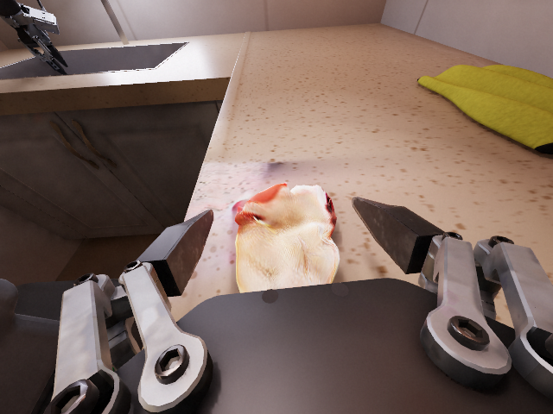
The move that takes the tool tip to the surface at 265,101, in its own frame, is 1 centimetre to the left, 9 centimetres up and 27 centimetres forward.
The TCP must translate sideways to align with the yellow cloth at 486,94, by 30 centimetres to the right.
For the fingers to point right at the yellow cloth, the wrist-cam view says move up.
